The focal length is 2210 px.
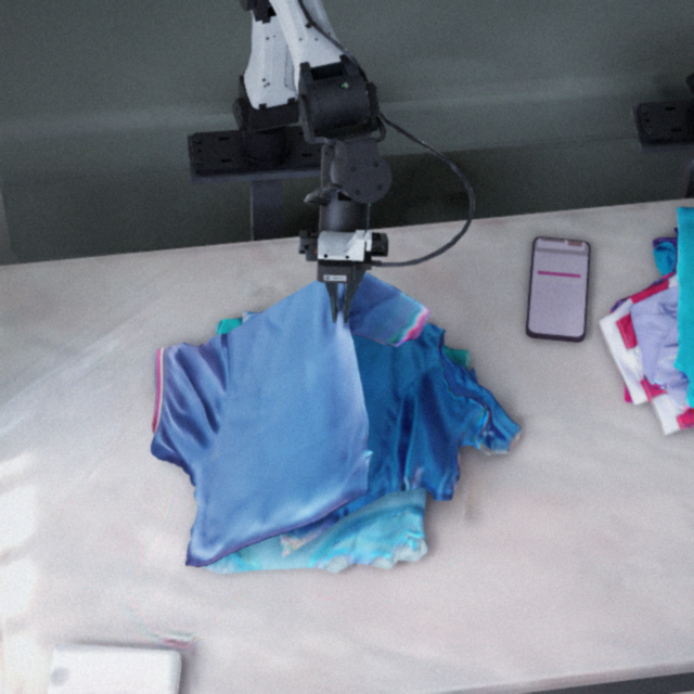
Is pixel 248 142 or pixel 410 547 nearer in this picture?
pixel 410 547

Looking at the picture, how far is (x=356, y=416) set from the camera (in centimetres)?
253.8

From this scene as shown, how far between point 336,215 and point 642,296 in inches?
20.68

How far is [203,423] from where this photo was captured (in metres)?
2.72

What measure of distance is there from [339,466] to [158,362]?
0.38 metres

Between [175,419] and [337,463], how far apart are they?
0.30 m

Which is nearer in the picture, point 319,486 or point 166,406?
point 319,486

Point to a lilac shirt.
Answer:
(663, 316)

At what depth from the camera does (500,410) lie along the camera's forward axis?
2.75 m

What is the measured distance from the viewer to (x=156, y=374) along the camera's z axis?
279.2 centimetres

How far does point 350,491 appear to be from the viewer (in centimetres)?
248.8

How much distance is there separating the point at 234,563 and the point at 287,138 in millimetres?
654

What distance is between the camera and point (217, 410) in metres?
2.72

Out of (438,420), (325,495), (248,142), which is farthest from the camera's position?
(248,142)

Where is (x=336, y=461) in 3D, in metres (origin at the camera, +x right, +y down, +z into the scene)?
(-0.012, 0.131, 2.529)

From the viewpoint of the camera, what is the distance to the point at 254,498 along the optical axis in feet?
8.56

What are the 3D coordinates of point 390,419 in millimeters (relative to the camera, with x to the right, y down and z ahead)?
(54, 89, 2720)

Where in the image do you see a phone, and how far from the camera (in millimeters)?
(556, 279), 2894 millimeters

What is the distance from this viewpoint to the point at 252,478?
2626 millimetres
